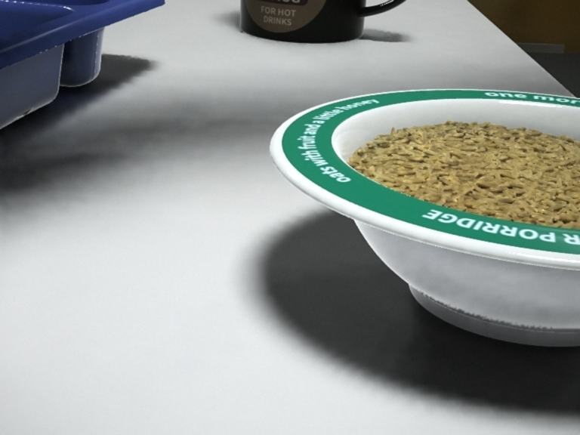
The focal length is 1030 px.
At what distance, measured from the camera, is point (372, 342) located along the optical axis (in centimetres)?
29.5

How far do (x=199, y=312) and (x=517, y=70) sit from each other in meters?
0.40

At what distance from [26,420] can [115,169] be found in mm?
191

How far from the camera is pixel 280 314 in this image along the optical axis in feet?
1.01

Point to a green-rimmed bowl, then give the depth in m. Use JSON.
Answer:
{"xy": [492, 260], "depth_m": 0.266}

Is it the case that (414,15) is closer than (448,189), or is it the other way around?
(448,189)

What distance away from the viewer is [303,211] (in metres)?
0.39

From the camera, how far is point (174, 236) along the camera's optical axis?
36.2 centimetres

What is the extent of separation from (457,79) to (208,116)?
0.579 feet

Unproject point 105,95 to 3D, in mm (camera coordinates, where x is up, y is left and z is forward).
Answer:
(64, 97, 537)

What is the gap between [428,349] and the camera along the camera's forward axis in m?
0.29

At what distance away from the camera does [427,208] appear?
0.861 feet

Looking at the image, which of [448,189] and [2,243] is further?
[2,243]

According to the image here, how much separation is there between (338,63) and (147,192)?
10.37 inches

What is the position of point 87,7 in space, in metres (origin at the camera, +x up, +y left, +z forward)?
(0.104, 0.100, 0.507)

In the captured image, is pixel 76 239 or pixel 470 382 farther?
pixel 76 239

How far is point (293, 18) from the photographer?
2.236 feet

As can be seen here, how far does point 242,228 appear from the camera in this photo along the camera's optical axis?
37.2 cm
